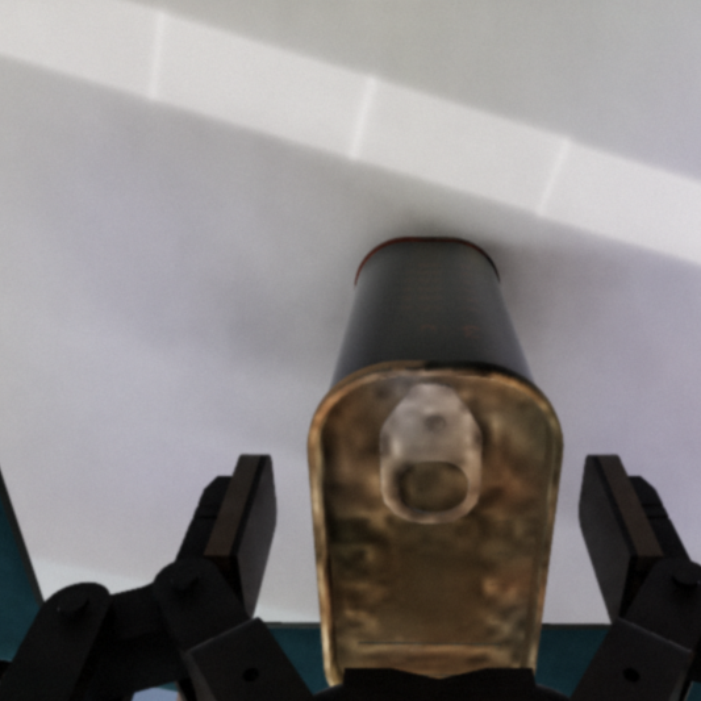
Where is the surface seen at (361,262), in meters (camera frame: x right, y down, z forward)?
(0.003, -0.026, 0.214)

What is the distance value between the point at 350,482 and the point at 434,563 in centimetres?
2.8

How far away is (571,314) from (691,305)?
3.6 cm

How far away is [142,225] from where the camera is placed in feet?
0.704

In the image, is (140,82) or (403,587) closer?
(403,587)

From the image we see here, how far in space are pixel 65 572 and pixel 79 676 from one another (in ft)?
0.587

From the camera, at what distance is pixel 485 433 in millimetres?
139

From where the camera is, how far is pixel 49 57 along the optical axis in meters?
0.196

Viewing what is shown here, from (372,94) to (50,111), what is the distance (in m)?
0.087

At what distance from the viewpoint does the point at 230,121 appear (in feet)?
0.654

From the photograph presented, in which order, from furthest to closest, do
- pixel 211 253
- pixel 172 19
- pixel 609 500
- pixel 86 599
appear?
pixel 211 253, pixel 172 19, pixel 609 500, pixel 86 599

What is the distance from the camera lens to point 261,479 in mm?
163

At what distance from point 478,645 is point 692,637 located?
0.199 ft

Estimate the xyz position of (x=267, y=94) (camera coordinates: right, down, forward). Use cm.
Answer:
(-2.2, -6.8, 19.5)

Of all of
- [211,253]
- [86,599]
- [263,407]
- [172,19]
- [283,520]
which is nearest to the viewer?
[86,599]

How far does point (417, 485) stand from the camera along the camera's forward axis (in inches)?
5.75

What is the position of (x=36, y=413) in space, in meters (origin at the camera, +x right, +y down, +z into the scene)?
(-0.104, 0.021, 0.248)

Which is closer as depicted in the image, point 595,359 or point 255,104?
point 255,104

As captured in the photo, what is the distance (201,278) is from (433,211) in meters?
0.073

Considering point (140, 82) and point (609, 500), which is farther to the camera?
point (140, 82)

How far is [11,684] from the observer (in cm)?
11.6

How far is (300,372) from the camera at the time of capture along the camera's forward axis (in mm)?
233

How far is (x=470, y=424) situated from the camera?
0.447 feet
